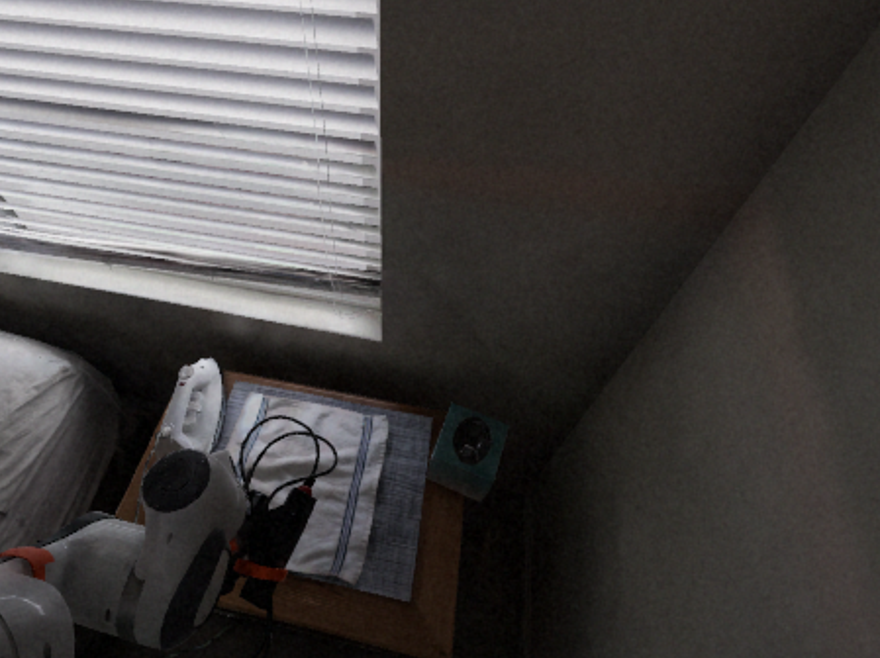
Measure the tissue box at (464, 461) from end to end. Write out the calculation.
True span: about 15.6 cm
Opposite edges: (454, 489), (483, 415)
Span in pixels = sqrt((483 - 454)^2 + (489 - 415)^2) = 79 px
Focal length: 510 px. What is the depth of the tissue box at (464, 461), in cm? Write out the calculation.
Depth = focal length * true span / span in pixels = 510 * 15.6 / 79 = 100.7 cm
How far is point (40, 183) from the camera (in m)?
0.98
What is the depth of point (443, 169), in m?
0.69
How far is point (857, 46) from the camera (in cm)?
47.3
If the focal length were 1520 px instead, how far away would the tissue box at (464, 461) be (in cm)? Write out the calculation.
Depth = focal length * true span / span in pixels = 1520 * 15.6 / 79 = 300.2 cm
